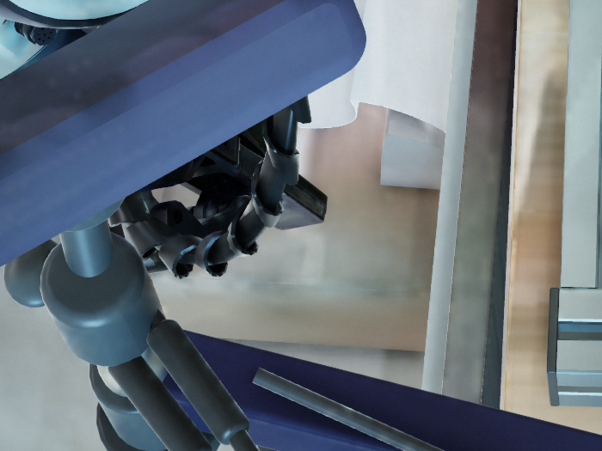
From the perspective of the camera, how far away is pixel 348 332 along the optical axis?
1.40m

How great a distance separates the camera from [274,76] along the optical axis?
651 millimetres

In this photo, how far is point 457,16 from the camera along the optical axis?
1.29m

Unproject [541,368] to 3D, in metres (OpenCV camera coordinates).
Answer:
(0.095, 0.057, 1.061)

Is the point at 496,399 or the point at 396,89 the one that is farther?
the point at 396,89

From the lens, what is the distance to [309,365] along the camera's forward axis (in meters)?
0.72

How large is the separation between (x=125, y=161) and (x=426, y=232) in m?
0.72

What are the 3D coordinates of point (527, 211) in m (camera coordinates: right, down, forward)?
(0.092, -0.006, 1.091)

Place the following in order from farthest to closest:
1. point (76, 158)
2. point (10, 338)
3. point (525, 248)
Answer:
1. point (10, 338)
2. point (525, 248)
3. point (76, 158)

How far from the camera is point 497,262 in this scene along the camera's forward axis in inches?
47.28

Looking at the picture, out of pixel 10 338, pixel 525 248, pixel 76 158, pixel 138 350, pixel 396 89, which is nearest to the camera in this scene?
pixel 76 158

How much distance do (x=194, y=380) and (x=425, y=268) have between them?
2.225 feet

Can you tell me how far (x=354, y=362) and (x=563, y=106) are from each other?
34.7 cm

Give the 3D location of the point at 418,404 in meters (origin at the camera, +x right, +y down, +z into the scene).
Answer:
(0.031, 0.048, 0.716)

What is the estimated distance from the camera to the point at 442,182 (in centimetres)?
125.2

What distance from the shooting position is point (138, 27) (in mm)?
660

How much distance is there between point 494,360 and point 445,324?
30 millimetres

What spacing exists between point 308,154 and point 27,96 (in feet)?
2.43

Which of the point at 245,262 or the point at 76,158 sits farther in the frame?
the point at 245,262

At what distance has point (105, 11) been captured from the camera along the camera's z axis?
72.5 cm

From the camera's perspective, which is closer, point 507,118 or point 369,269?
point 507,118

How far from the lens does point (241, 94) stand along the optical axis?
64.9 cm

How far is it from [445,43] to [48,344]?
11.15 inches
